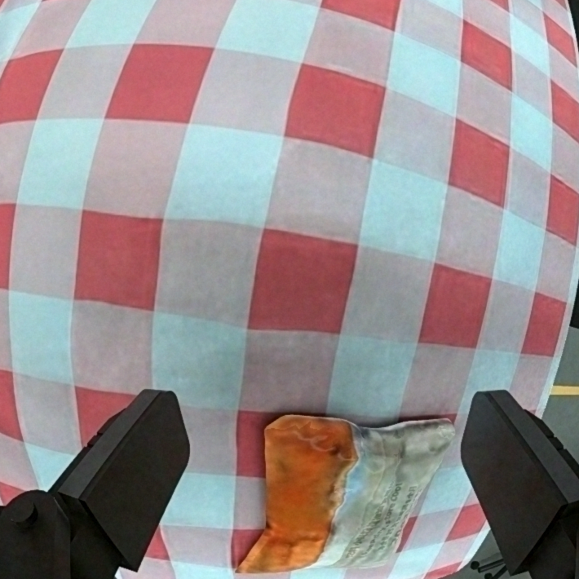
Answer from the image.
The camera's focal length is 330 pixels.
How far should the hand move laterally to line up with the spot at <504, 249>?

3.9 inches right to line up with the spot at <504, 249>.

How far should the hand move laterally to line up with the spot at <357, 83>?

0.5 inches right to line up with the spot at <357, 83>.

Does the TCP fall short of the spot at <504, 249> after 9.4 inches along its heading? True or false?

False

